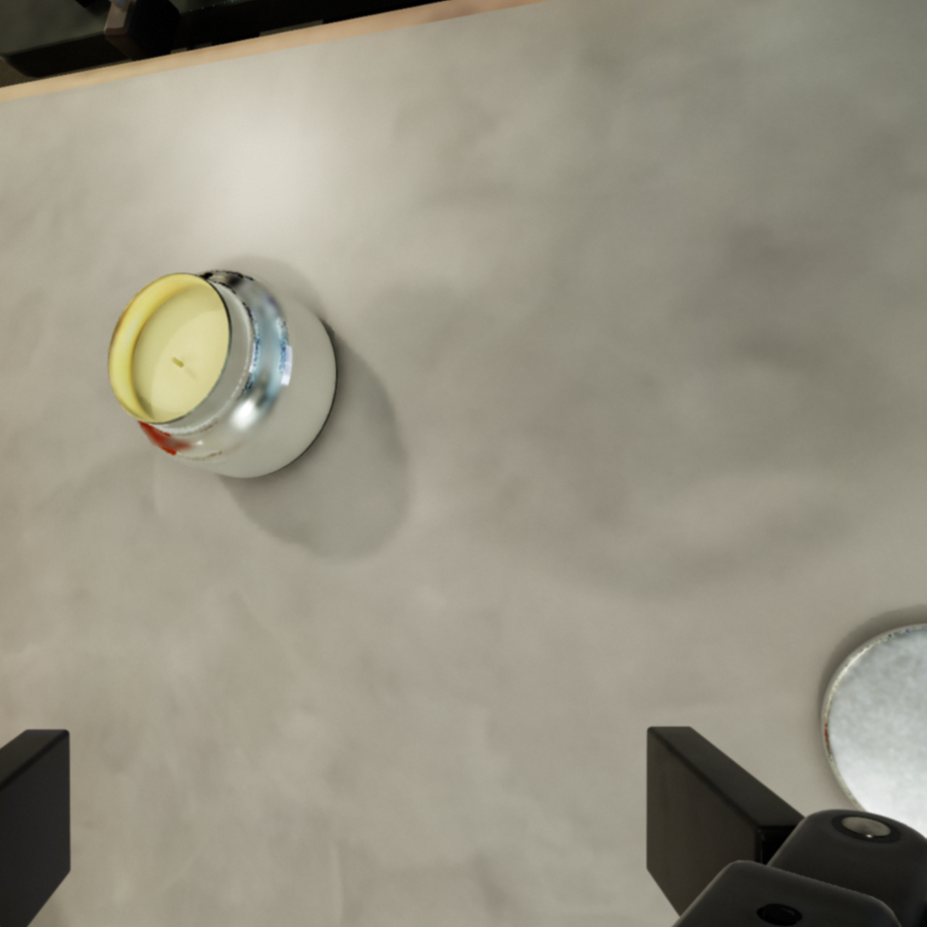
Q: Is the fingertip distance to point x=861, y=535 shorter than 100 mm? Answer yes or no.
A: no
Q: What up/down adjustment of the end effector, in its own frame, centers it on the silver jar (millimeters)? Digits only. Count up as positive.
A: 72
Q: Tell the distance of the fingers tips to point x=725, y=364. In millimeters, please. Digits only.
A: 204
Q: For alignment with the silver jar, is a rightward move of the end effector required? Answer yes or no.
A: no
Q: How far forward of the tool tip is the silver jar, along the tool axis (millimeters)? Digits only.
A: 165
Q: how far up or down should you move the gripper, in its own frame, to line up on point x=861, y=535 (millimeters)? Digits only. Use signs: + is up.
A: 29
